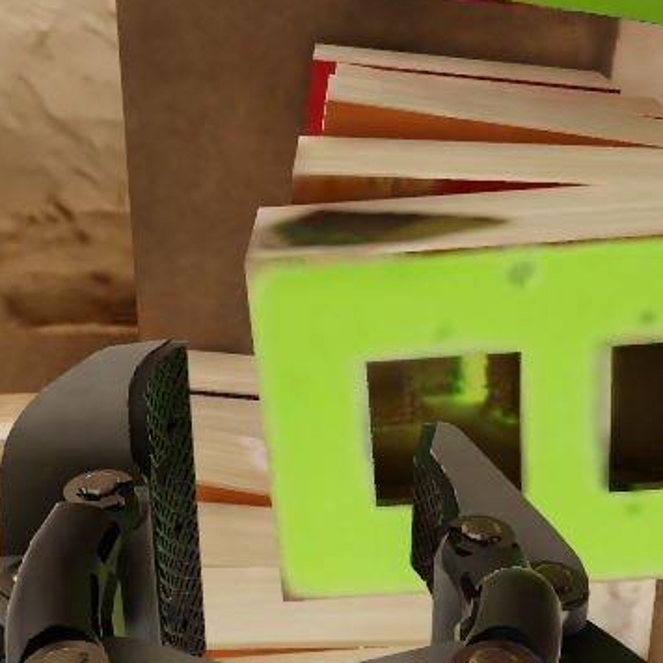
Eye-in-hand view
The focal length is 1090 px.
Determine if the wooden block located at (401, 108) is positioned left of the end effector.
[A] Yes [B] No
B
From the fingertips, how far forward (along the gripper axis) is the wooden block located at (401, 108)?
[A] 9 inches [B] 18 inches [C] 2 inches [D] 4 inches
D
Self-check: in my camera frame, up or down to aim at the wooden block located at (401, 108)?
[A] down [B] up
B
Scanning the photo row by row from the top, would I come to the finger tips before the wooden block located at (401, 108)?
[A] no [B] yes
A
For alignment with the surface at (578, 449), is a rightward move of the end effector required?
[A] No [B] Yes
B
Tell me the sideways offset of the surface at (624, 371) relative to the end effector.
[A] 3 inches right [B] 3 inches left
A
